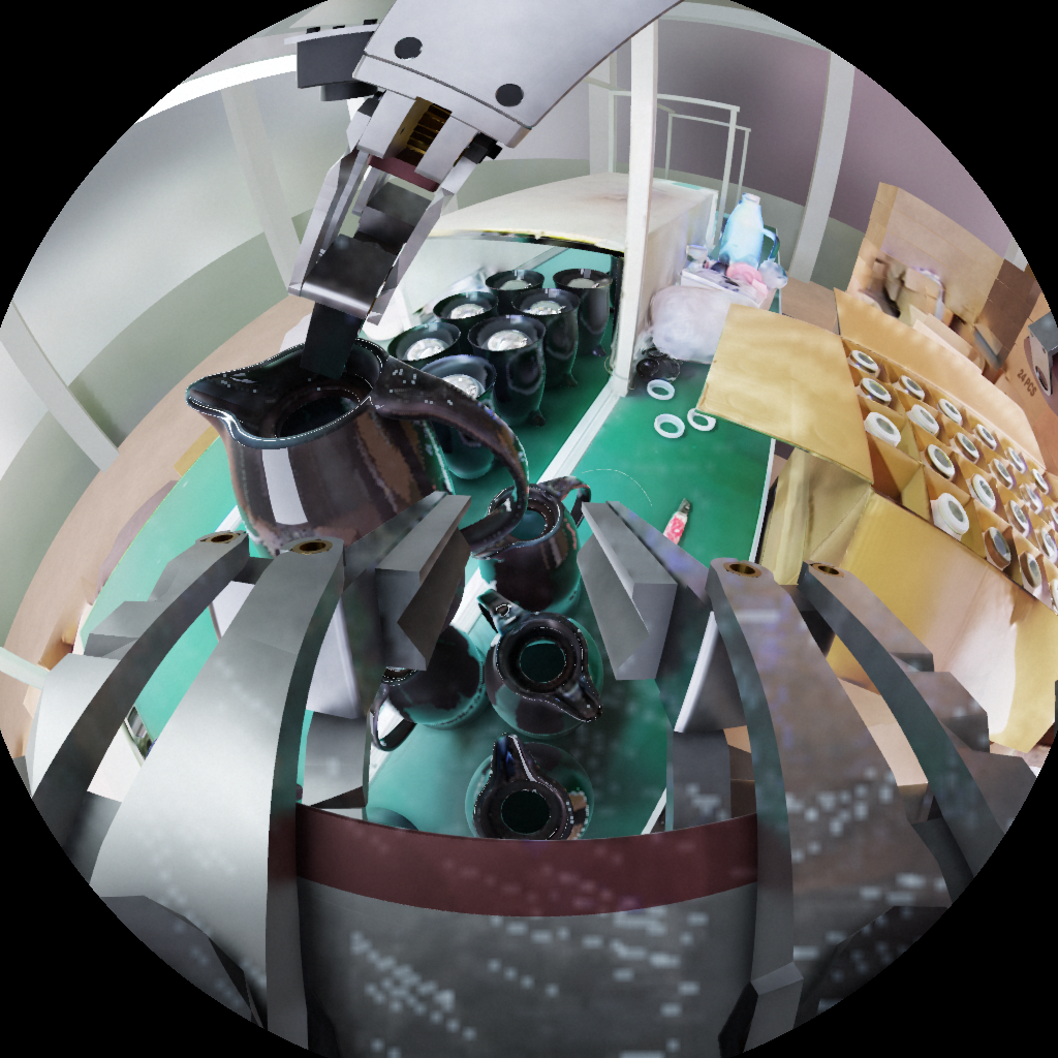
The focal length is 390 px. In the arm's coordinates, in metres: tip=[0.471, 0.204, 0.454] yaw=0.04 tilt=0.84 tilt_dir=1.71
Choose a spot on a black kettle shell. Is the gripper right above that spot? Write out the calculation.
Black kettle shell: pixel (550, 707)
Spot straight below the gripper: (546, 698)
Gap right in the picture ≈ 0.007 m
Gap up in the picture ≈ -0.030 m
Picture right, in the arm's axes = (cos(yaw), sin(yaw)) = (cos(0.04), sin(0.04)) = (0.999, 0.040)
Picture up, in the arm's axes = (-sin(yaw), cos(yaw)) = (-0.040, 0.999)
Move = gap right · picture right + gap up · picture up = 0.007 · (0.999, 0.040) + (-0.030) · (-0.040, 0.999) = (0.008, -0.030) m
New position = tip + move = (0.471, 0.204) + (0.008, -0.030) = (0.479, 0.174) m
Length of the move = √(0.008² + (-0.030)²) = 0.031 m
Lined up (within 0.02 m)? 0.031 ≥ 0.02, so no
